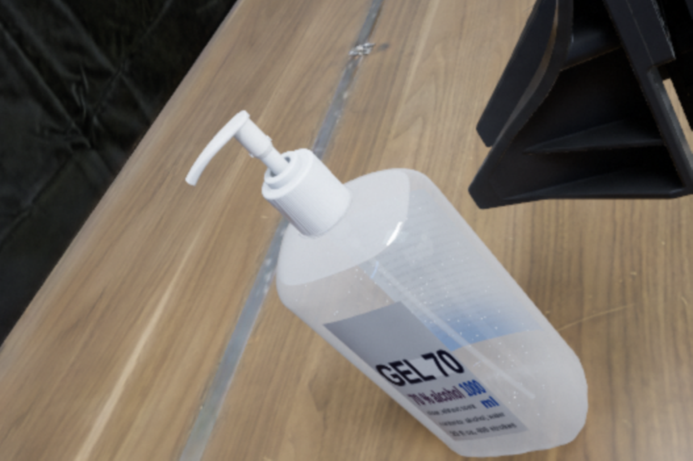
open gripper how much for the large plastic dispenser near 413,329? Roughly is fine. Spell it out. Nine centimetres
How much distance separates the camera from the large plastic dispenser near 413,329? Roughly is fine. Spell it out. Thirty-one centimetres
